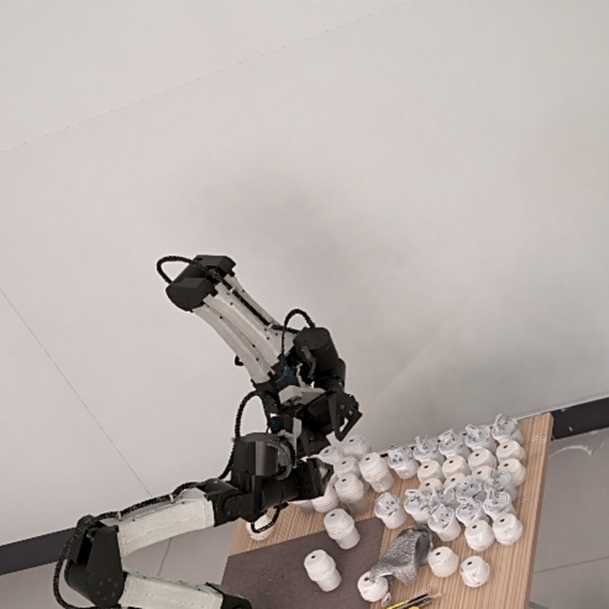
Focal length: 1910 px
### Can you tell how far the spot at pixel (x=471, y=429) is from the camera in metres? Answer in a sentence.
It's about 3.35 m away.

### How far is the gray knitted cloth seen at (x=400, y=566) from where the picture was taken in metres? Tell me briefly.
Roughly 3.17 m.

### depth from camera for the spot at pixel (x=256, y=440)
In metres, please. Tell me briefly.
Estimated at 3.13 m.

